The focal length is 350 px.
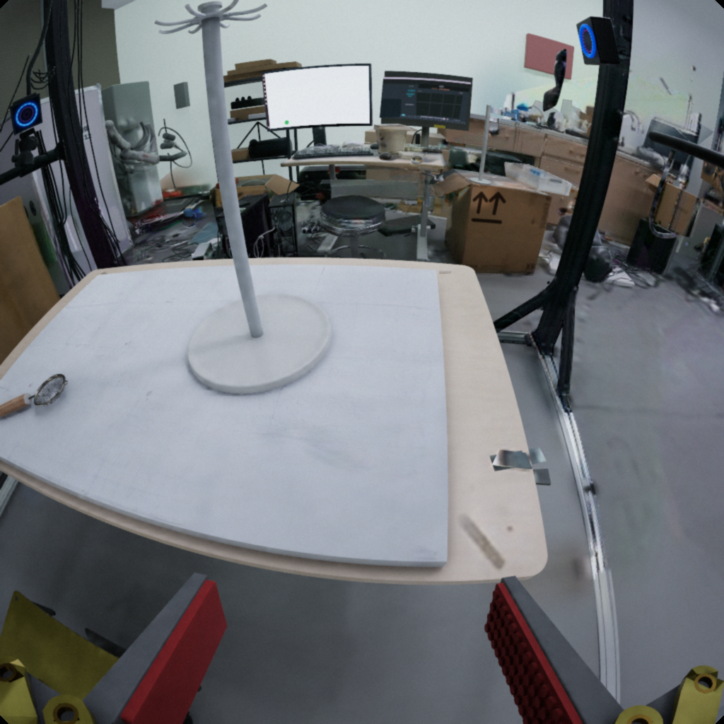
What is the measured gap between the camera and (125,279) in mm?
645

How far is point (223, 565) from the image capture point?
77.8 cm

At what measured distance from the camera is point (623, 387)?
4.081 ft

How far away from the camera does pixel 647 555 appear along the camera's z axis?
0.714 metres

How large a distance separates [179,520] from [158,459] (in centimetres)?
8.2

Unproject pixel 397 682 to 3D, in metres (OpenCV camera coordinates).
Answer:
(0.083, 0.747, 0.567)

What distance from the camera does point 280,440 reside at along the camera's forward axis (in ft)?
1.174

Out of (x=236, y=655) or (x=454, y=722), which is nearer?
(x=454, y=722)

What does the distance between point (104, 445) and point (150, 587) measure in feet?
2.261

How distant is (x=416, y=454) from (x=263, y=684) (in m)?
0.757

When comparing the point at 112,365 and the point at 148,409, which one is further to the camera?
the point at 112,365

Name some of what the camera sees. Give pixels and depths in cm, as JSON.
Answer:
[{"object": "small mesh strainer", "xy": [11, 405], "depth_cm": 35.0}, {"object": "stool", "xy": [341, 211], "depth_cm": 144.8}, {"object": "white stand", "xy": [227, 356], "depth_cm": 44.1}]

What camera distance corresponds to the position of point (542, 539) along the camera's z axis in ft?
0.941

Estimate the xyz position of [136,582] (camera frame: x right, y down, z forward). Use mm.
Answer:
(-638, 624, 699)

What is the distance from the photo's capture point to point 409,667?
0.596 meters

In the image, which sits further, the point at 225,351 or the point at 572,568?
the point at 572,568

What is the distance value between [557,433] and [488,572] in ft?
3.313

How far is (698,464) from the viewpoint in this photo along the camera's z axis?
35.95 inches
